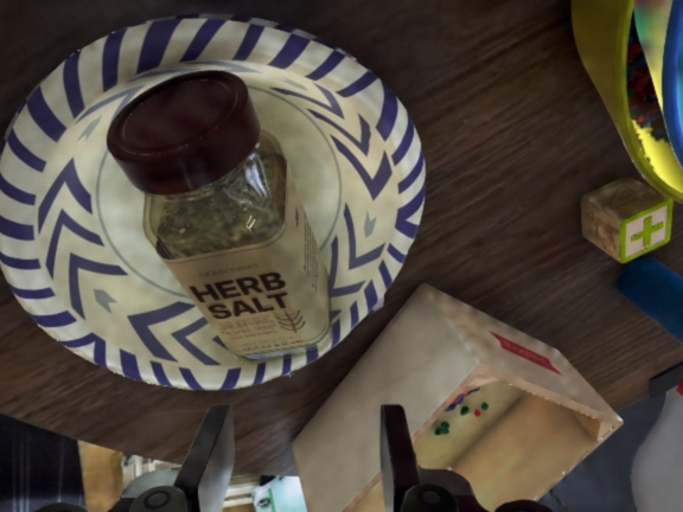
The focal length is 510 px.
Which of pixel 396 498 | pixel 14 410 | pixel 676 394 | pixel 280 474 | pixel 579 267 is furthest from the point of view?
pixel 676 394

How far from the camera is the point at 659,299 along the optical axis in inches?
11.57

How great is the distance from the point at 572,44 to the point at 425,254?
11.6 cm

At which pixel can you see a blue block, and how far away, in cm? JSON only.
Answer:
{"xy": [676, 298], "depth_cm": 28.7}

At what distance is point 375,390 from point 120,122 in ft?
0.603

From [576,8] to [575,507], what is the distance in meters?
1.783

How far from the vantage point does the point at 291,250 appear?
0.165m

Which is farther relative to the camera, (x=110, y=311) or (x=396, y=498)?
(x=110, y=311)

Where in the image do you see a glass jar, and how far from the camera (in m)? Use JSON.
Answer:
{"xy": [224, 261], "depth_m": 0.161}

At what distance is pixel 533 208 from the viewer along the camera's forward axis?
0.884 ft

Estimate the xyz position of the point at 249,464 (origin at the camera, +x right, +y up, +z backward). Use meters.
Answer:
(-0.056, -0.128, -0.314)

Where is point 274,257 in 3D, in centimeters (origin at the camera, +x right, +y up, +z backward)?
(-2.1, -0.1, -16.1)

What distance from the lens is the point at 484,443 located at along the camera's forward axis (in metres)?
0.353

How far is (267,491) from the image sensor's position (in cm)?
66.8

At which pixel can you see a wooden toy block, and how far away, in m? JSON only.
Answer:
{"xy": [630, 234], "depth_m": 0.257}

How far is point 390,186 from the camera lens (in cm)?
19.7

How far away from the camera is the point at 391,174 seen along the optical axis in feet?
0.634

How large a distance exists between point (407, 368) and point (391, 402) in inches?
0.75

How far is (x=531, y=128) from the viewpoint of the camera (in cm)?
24.3

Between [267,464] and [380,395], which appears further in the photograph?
[267,464]
